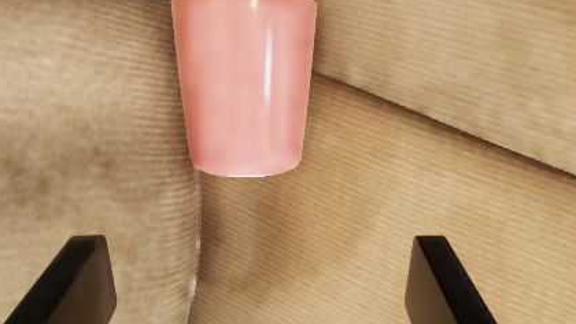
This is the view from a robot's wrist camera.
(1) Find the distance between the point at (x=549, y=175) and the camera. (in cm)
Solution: 18.8 cm
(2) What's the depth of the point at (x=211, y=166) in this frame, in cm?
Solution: 19.1 cm
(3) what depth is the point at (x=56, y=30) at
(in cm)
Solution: 16.6 cm
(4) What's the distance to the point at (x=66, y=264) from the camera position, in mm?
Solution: 85 mm
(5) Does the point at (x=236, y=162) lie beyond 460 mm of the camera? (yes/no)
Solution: No
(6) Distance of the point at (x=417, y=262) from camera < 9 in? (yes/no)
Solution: Yes
